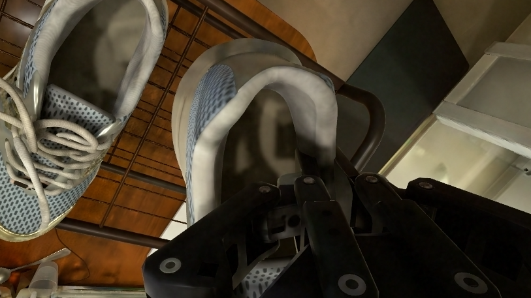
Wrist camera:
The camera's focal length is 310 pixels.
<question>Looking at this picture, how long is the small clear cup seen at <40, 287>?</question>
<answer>I make the small clear cup seen at <40, 287> about 2.8 in.</answer>
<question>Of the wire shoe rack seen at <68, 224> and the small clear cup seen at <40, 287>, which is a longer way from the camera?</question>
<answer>The small clear cup, by depth.</answer>
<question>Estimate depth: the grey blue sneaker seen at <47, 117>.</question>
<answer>Roughly 8.1 in.</answer>
